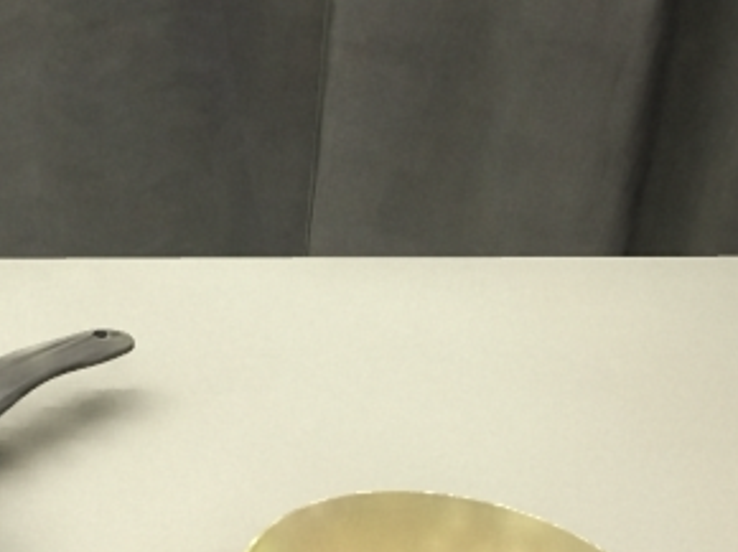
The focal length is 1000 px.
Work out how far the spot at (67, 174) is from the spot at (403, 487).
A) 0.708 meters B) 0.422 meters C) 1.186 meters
B)
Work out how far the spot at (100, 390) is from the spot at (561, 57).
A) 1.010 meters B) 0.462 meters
B)
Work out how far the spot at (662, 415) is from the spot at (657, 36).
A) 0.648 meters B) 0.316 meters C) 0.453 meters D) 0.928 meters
C)
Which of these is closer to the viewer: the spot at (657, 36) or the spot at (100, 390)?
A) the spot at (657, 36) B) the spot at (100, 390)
B)
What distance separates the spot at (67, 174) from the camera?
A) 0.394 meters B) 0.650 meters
B)
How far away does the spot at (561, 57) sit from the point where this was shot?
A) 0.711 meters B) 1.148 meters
A)
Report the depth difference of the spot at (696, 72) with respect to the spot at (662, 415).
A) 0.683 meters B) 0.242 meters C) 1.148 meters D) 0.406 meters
D)
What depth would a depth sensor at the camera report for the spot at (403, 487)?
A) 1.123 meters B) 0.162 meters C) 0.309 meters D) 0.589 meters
C)
